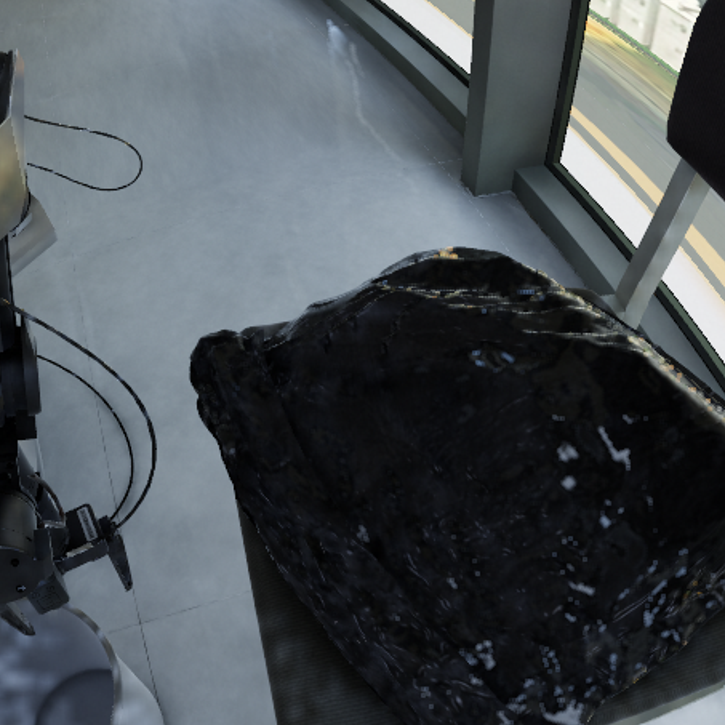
Estimate the camera's range to the spot at pixel 44,330.
[1] 47.2 inches
[2] 18.2 inches
[3] 29.3 inches
-> [1] 47.2 inches
Estimate the camera's range to the black bag seen at 440,421.
[1] 9.1 inches
[2] 18.4 inches
-> [2] 18.4 inches
Estimate the camera's range to the spot at pixel 378,157.
[1] 124.9 inches
[2] 59.6 inches
-> [2] 59.6 inches
Estimate the camera's range to the spot at pixel 432,276.
[1] 106.3 inches
[2] 48.6 inches
[3] 22.2 inches
-> [3] 22.2 inches
